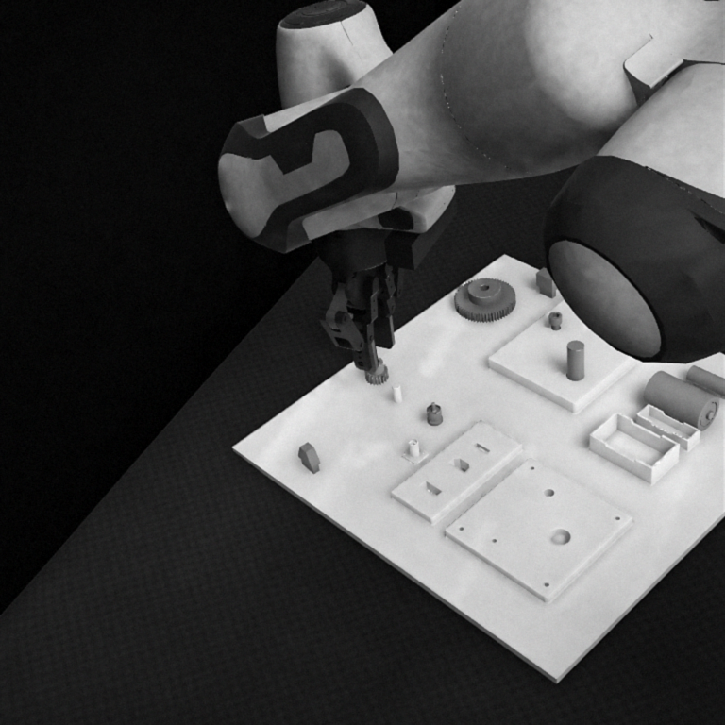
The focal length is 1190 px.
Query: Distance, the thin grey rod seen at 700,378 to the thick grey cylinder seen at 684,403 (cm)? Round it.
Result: 6
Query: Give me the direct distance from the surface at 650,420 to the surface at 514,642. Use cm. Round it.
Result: 27
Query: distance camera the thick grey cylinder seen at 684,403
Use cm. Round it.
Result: 104
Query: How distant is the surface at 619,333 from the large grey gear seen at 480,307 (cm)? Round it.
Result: 69
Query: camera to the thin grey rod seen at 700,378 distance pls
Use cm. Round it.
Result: 109
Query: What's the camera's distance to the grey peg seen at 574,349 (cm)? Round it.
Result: 108
